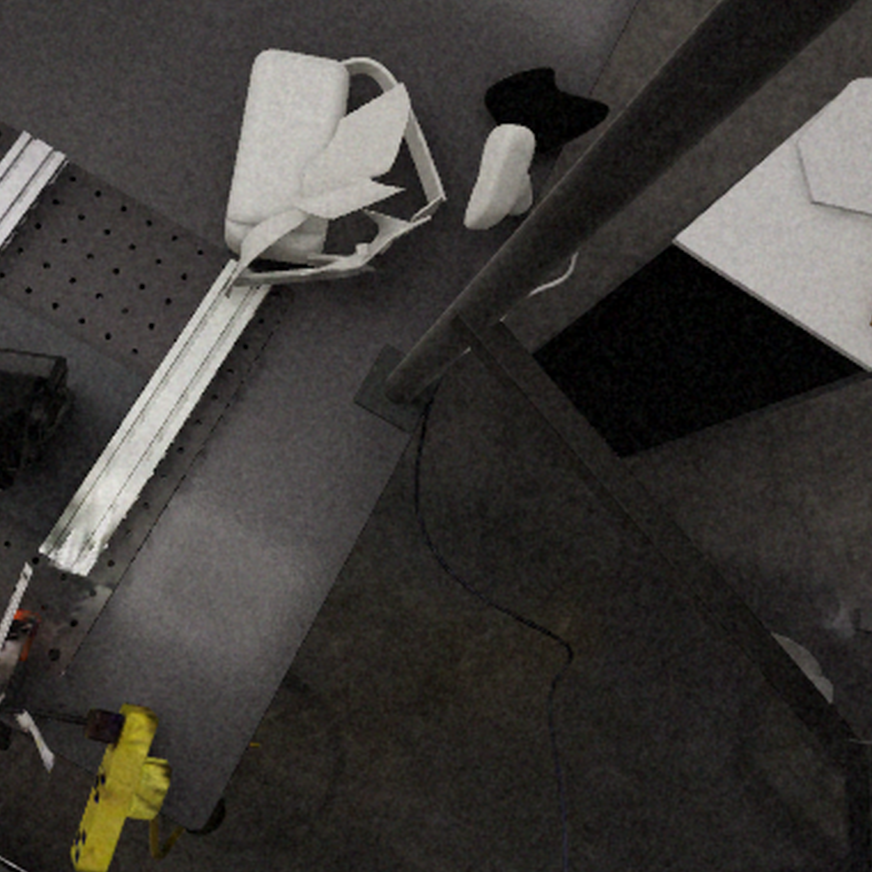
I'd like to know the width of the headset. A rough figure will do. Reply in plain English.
I'd estimate 18 cm.

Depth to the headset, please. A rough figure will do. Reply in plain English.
It's 87 cm away.

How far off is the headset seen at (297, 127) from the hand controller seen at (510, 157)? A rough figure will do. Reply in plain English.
Straight line: 18 cm.

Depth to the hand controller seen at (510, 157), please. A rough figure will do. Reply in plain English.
It's roughly 85 cm from the lens.

